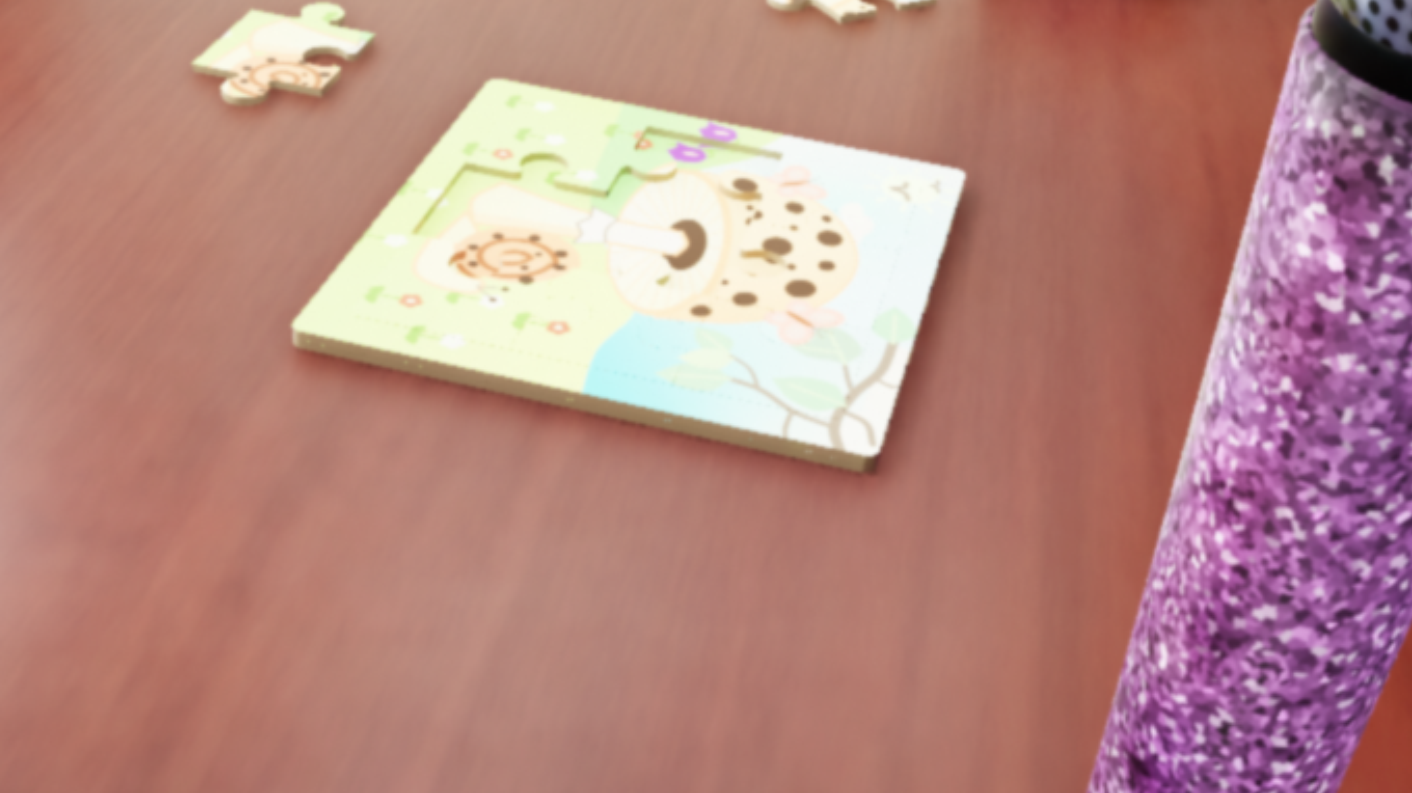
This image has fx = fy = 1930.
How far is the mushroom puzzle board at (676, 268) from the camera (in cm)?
51.2
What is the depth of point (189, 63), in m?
0.580
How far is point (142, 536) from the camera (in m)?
0.407
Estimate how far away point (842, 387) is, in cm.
46.4
